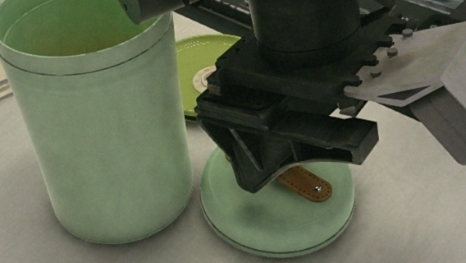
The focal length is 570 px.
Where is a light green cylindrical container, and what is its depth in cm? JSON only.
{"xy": [76, 99], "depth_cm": 30.7}
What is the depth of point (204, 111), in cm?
32.2
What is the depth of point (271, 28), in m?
0.288
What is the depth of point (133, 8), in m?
0.251
